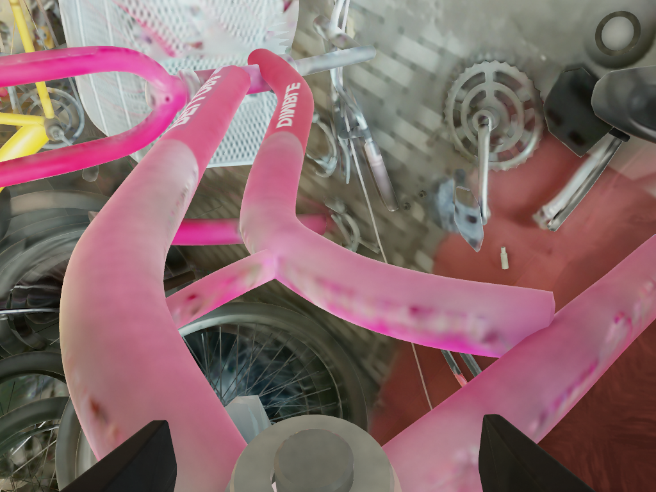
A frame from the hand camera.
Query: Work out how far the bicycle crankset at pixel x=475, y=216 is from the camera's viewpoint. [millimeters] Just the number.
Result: 703
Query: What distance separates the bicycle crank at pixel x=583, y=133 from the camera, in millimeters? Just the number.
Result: 590
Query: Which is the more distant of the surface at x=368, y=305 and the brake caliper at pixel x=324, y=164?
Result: brake caliper at pixel x=324, y=164
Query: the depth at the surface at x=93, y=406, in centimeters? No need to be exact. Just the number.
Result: 16
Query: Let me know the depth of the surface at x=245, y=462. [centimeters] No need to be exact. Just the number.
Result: 11
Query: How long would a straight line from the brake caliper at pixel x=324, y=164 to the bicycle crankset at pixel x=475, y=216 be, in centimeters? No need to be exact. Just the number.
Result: 36
